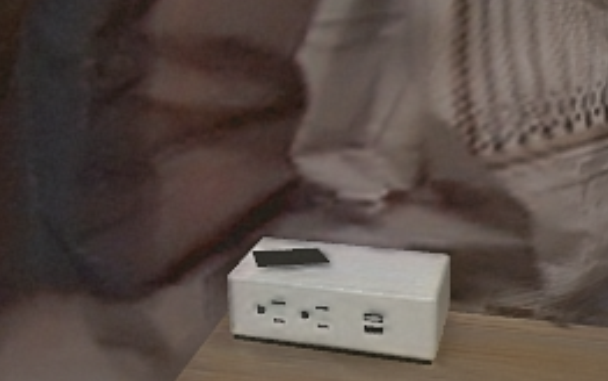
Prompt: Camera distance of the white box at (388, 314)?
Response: about 498 mm

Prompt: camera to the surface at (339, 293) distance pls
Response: about 504 mm

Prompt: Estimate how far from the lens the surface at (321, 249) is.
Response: about 562 mm

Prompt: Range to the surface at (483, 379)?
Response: about 486 mm

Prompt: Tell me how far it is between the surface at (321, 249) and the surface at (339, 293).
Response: about 63 mm

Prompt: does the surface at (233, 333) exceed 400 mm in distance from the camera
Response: yes

